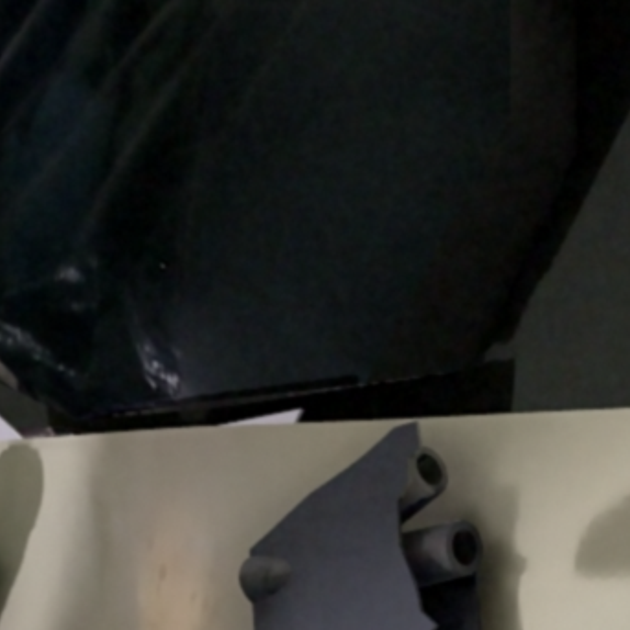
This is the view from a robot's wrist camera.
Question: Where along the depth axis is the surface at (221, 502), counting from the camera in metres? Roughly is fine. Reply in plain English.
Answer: The depth at the surface at (221, 502) is 0.3 m.

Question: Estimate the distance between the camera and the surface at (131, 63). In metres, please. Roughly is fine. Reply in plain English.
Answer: From the lens, the surface at (131, 63) is about 1.5 m away.

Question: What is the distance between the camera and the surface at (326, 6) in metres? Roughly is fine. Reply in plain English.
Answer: Along the camera's viewing axis, the surface at (326, 6) is 1.2 m out.

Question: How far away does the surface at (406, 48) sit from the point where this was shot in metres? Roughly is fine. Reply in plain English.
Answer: The estimated depth of the surface at (406, 48) from the camera is 1.2 m.

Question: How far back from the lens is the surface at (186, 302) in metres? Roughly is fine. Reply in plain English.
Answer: The camera sees the surface at (186, 302) at a depth of 1.3 m.

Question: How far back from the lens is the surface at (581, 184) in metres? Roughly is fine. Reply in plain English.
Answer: The distance between the camera and the surface at (581, 184) comes out to 1.3 m.

